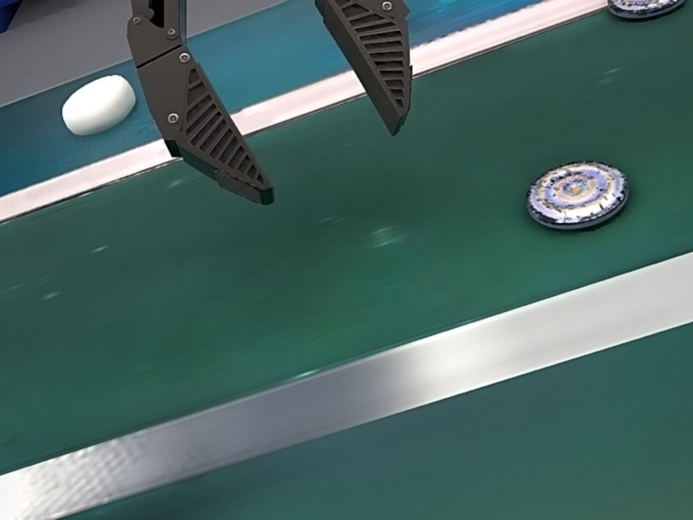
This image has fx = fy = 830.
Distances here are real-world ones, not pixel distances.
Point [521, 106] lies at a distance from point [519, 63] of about 5 cm.
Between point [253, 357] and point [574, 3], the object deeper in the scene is point [574, 3].
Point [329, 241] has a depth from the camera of 44 cm.
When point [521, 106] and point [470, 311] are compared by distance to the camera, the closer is point [470, 311].
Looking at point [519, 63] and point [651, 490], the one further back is point [519, 63].
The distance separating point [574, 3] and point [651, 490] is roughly 37 cm.
